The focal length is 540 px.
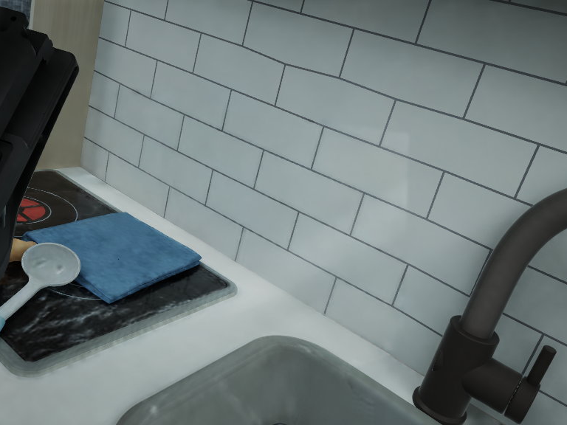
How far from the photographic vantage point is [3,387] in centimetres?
28.3

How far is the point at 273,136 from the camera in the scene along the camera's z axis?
1.488ft

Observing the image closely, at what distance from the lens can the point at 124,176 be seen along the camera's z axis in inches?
22.45

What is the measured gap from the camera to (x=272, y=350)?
38.3 cm

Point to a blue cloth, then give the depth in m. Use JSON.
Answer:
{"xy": [148, 256], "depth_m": 0.436}

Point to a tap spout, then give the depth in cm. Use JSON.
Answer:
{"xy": [478, 319], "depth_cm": 34.1}

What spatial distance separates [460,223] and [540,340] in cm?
9.0

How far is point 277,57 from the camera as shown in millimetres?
440

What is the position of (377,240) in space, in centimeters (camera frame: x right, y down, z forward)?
(7.1, 2.2, 41.3)

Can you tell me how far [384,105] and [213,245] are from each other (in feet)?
0.695

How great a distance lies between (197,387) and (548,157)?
25.7 cm

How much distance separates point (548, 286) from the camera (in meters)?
0.351

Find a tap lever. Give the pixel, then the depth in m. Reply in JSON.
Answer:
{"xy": [522, 398], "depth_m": 0.331}

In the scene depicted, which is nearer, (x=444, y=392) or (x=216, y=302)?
(x=444, y=392)

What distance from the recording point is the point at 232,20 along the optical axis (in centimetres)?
46.0

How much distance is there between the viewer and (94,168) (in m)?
0.597

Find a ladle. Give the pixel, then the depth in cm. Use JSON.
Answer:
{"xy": [42, 274], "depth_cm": 37.9}

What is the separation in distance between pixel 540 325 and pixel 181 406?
0.234 metres

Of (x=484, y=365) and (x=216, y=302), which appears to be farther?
(x=216, y=302)

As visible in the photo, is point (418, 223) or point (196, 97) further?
point (196, 97)

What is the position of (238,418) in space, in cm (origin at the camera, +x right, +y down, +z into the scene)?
(-3.0, 13.8, 35.8)
